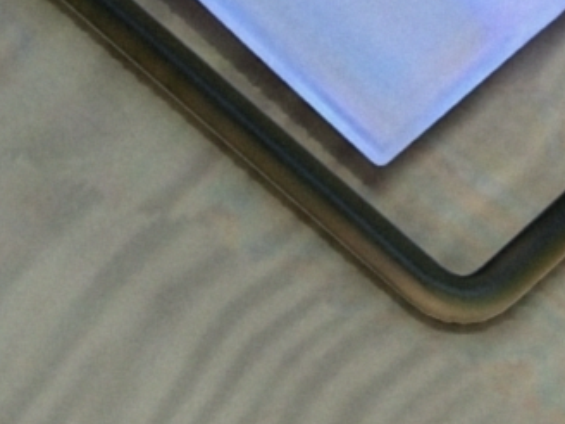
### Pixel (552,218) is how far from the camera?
87.5 centimeters

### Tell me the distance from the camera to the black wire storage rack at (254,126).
88.2 centimeters

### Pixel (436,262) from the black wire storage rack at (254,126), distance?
3.1 centimeters

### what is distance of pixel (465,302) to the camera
87.0 centimeters

